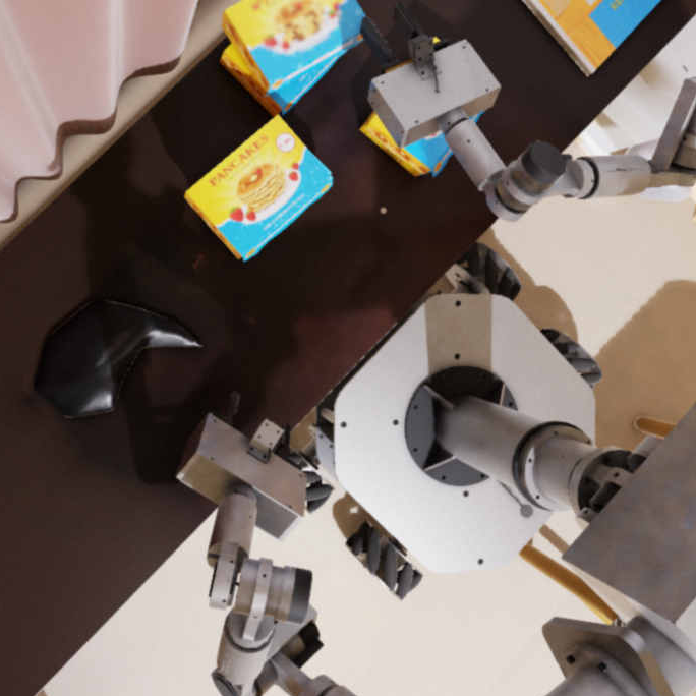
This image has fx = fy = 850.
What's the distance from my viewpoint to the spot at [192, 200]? approx. 1107 millimetres
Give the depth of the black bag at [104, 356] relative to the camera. approx. 1197 millimetres
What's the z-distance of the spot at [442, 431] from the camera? approx. 1713 millimetres
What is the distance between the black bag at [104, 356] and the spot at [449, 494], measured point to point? approx. 862 millimetres
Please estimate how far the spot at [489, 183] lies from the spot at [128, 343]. approx. 553 millimetres
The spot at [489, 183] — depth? approx. 1025 millimetres
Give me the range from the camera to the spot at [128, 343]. approx. 1206 millimetres
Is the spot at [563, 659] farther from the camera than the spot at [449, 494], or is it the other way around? the spot at [449, 494]
